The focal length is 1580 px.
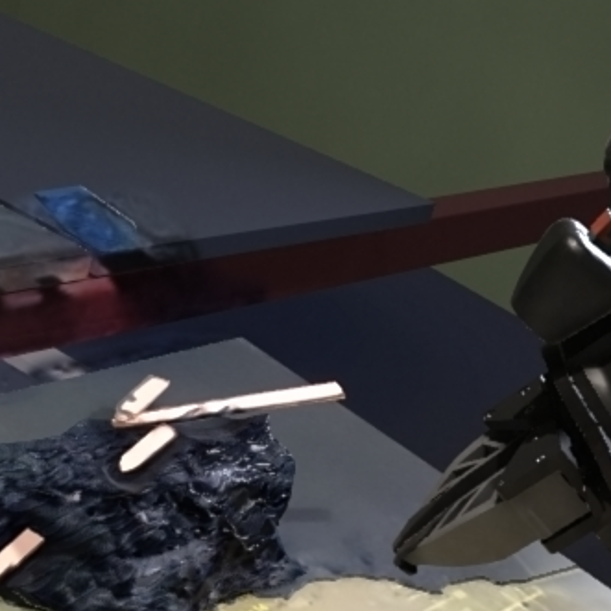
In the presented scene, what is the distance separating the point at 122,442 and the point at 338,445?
7.10 inches

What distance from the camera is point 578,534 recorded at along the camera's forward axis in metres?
0.613

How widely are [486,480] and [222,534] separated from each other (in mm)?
117

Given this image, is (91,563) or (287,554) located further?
(287,554)

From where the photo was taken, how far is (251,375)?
2.906 ft

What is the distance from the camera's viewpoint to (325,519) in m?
0.769

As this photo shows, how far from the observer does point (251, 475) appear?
691 mm

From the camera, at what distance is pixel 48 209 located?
99.1cm

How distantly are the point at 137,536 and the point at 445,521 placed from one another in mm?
125

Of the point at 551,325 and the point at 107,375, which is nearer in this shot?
the point at 551,325

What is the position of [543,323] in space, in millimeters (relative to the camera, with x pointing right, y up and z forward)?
(90, -7, 592)

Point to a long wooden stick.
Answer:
[275,401]

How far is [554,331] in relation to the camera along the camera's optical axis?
593 mm

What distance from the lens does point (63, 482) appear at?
67.0cm

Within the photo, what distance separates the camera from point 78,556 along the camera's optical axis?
63.7 centimetres

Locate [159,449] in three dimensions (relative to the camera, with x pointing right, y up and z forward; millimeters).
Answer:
(-63, -62, 681)

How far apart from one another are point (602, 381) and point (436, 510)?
9.8 centimetres

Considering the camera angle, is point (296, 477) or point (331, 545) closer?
point (331, 545)
